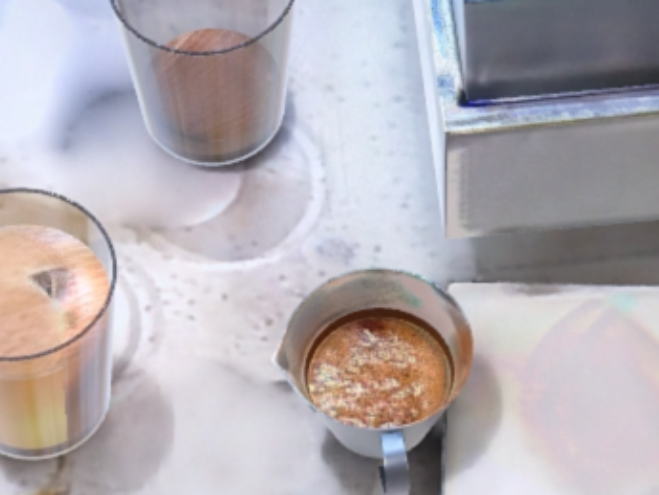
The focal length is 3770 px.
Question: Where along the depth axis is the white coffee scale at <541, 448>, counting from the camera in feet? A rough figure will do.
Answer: 5 feet

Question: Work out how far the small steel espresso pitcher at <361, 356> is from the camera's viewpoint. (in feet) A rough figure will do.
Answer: 5 feet

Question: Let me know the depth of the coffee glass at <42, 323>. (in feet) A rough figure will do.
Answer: 5 feet

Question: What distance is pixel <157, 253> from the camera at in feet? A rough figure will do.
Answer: 5 feet

